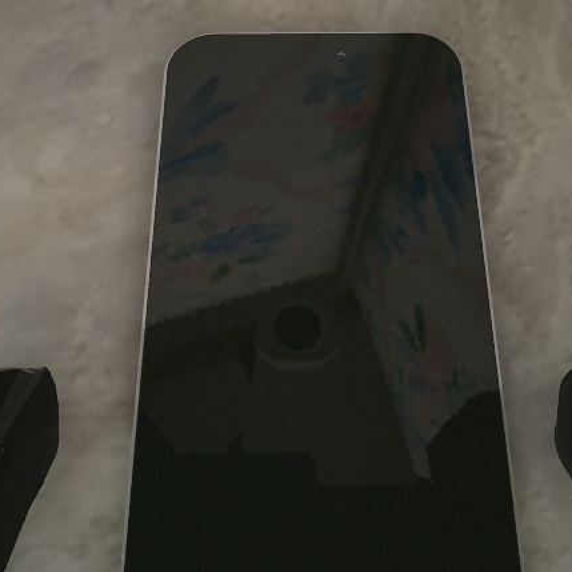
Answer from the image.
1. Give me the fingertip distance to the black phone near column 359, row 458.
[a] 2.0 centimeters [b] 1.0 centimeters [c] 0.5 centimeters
a
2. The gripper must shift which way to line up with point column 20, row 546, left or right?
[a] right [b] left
b
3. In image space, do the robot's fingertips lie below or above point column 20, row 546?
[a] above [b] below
a
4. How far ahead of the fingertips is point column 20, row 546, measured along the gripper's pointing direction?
0.9 centimeters
